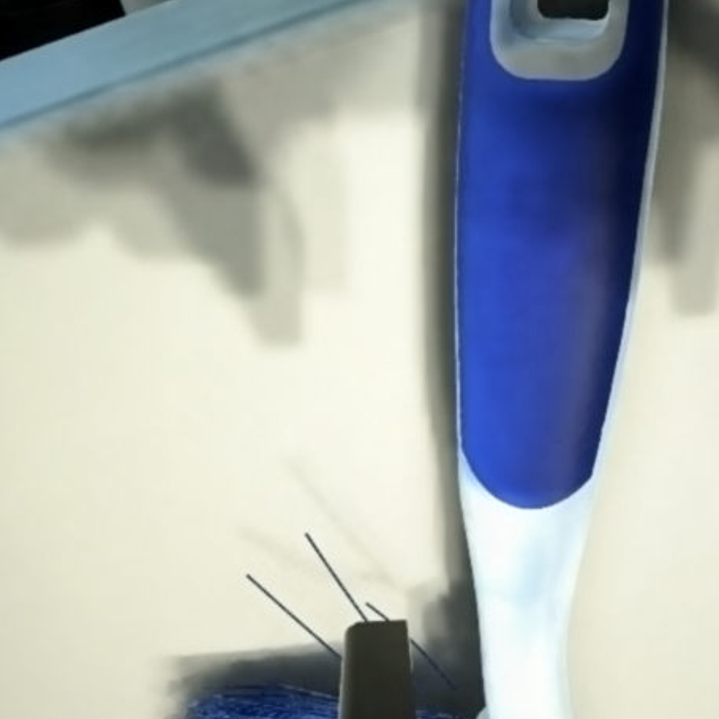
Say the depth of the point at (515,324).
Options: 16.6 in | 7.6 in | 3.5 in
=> 7.6 in
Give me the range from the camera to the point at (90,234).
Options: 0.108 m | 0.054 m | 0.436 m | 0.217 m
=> 0.217 m
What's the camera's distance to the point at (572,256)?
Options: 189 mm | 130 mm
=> 189 mm
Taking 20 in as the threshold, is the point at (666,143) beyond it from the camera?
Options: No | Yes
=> No
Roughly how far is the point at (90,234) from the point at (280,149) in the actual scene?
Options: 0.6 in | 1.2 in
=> 1.2 in
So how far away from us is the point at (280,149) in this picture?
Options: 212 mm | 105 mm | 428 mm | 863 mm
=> 212 mm
